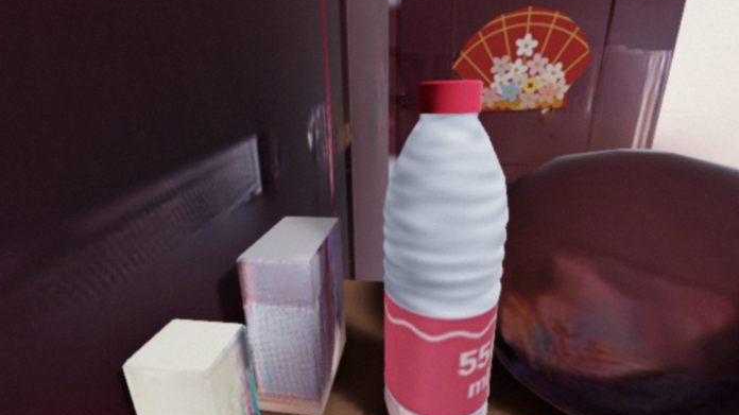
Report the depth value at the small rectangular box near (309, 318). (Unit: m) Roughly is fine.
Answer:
0.20 m
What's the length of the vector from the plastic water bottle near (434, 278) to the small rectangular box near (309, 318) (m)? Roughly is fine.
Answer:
0.08 m
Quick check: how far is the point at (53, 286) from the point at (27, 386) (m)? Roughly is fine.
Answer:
0.03 m
